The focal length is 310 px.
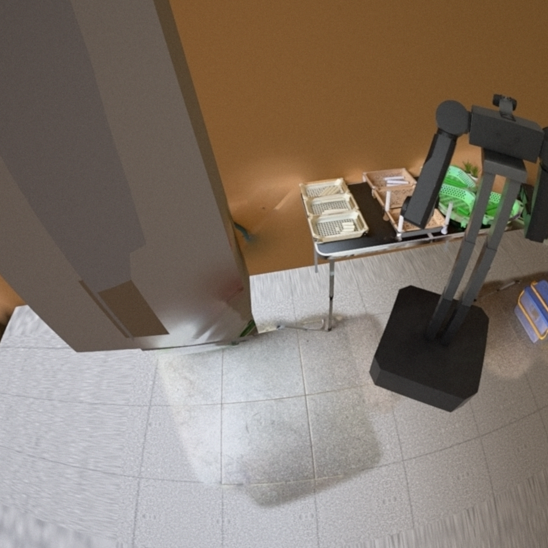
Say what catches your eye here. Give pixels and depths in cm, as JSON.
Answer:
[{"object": "cream basket tray", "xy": [321, 227], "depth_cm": 154.2}, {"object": "beige tray", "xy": [373, 179], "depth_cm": 178.3}]

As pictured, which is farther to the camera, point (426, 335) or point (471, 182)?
point (471, 182)

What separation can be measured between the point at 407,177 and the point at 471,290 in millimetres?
877

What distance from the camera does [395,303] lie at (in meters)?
1.698

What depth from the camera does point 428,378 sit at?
1.357m

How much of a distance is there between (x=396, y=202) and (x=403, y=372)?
91.5 centimetres

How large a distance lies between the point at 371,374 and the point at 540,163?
1335 millimetres

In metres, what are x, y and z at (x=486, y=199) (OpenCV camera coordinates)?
(0.727, -0.247, 0.851)

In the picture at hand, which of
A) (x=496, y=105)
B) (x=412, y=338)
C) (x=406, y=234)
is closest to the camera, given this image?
(x=496, y=105)

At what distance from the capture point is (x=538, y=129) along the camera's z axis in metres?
0.654

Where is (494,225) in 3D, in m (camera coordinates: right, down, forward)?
(0.807, -0.169, 0.914)

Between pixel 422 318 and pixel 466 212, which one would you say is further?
pixel 422 318

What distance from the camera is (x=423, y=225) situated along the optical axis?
98.4 centimetres

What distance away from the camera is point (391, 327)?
5.243ft

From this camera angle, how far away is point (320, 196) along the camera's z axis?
1670 millimetres

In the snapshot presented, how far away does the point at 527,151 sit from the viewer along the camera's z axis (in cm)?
71.7

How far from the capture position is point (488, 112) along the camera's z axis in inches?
29.64

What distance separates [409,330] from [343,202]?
0.802m
